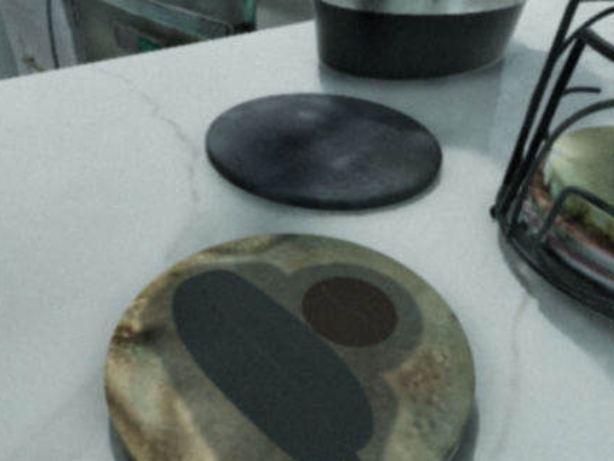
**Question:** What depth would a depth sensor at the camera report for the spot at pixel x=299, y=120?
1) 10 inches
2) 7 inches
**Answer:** 1

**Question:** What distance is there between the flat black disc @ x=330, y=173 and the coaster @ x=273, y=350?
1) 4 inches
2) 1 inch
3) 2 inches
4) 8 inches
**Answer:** 1

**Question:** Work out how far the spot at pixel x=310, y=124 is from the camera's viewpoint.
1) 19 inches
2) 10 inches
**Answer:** 2

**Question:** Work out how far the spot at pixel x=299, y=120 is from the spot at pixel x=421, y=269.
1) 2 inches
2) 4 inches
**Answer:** 2

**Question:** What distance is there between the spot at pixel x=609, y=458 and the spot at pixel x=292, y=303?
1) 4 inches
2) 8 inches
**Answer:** 1

